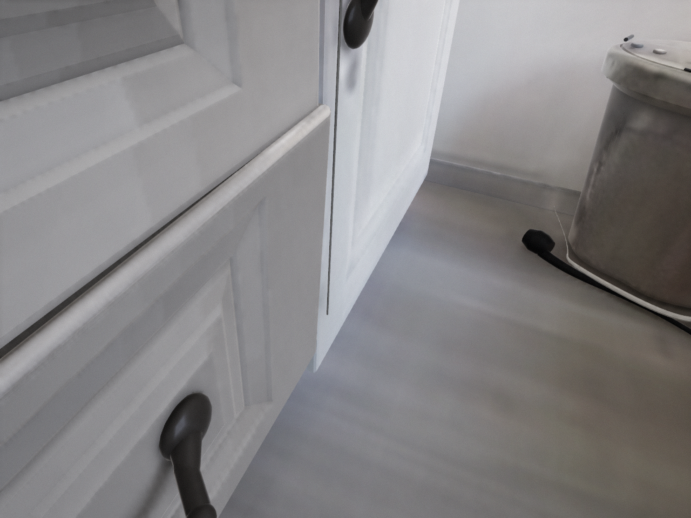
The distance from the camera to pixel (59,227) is 9.9 cm.
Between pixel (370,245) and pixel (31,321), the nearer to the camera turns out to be pixel (31,321).
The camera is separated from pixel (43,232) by 9.6 cm.
